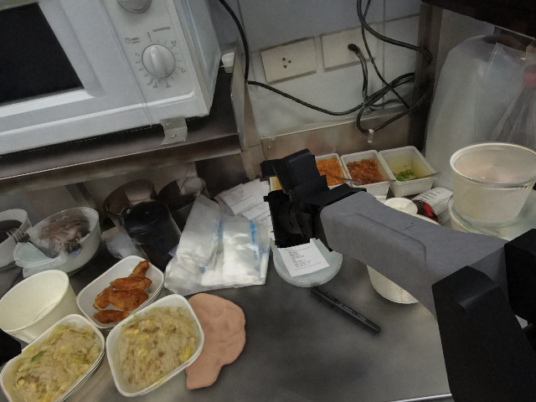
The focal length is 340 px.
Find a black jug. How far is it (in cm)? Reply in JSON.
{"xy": [148, 219], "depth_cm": 66.1}
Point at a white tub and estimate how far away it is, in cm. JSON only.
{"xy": [38, 264], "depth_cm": 71.4}
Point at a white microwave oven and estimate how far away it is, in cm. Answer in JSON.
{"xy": [131, 26], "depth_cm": 39.5}
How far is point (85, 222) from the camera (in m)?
0.801
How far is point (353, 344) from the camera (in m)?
0.543
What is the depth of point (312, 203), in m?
0.408
